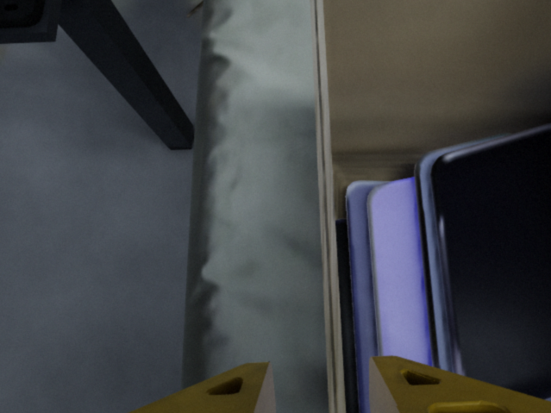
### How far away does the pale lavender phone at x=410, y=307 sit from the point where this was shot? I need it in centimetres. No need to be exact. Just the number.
25

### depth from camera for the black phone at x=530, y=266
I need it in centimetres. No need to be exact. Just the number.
23

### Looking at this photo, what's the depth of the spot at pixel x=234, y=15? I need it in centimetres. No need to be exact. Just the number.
34

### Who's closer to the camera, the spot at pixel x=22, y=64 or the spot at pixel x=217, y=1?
spot at pixel x=217, y=1

